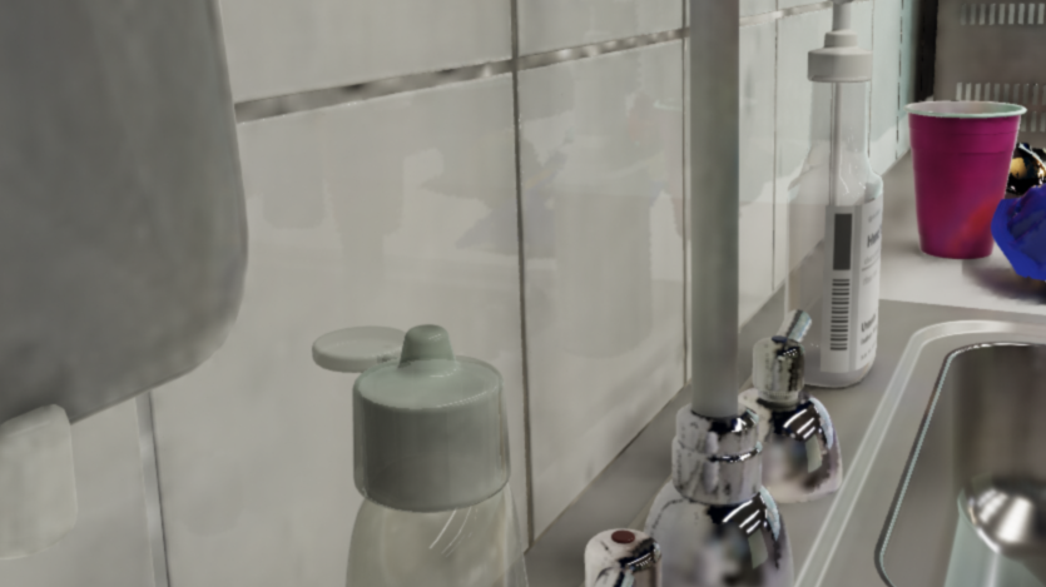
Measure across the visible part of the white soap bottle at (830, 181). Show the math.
Real size ≈ 5.2 cm
Edges: (791, 180), (882, 183)
Apparent size = √((882 − 791)² + (183 − 180)²) = 91 px
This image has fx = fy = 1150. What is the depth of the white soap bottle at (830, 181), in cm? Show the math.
Distance from the camera = focal length × real size ÷ apparent size = 1150 × 5.2 ÷ 91 = 65.7 cm
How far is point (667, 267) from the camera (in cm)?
61.0
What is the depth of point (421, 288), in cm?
38.2
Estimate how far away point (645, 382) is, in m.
0.591
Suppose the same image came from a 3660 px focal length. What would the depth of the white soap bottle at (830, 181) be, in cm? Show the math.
Distance from the camera = focal length × real size ÷ apparent size = 3660 × 5.2 ÷ 91 = 209.1 cm
